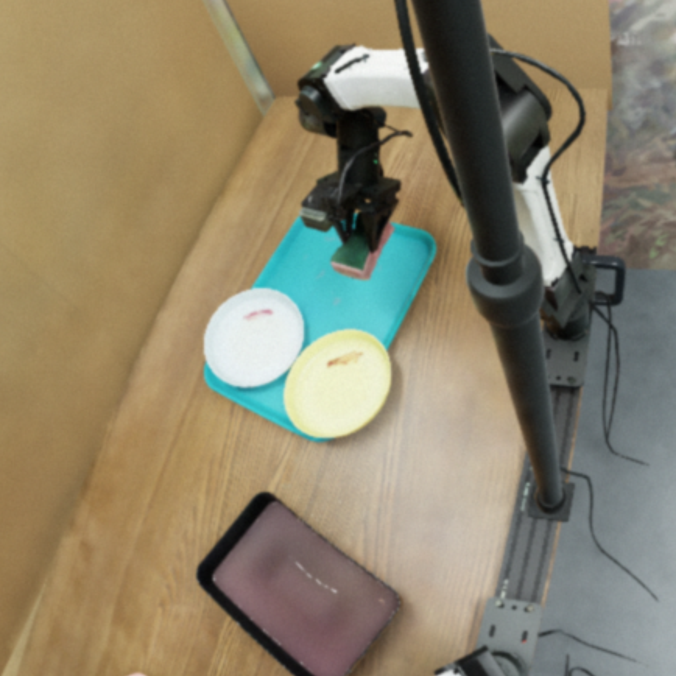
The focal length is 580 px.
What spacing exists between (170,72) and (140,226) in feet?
1.016

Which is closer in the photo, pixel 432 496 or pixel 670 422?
pixel 432 496

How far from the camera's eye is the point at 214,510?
91.4 cm

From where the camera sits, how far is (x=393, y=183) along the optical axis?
2.475ft

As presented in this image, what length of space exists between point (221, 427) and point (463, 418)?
1.317ft

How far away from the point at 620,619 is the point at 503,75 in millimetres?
1298

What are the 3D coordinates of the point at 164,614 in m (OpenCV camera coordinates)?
(-0.286, 0.455, 0.858)

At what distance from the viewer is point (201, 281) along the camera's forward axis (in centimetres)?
115.2

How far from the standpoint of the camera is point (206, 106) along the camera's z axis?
1157 mm

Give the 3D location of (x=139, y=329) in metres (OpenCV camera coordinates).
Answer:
(-0.389, -0.002, 1.112)

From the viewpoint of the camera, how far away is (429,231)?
1010 mm

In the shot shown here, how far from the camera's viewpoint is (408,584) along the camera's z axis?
759mm

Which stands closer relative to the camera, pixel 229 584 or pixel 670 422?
pixel 229 584

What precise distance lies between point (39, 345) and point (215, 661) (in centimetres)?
56.2

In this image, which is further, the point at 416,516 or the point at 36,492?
the point at 36,492

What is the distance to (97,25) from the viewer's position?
2.816 ft

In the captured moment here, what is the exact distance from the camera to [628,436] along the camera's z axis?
1392 mm
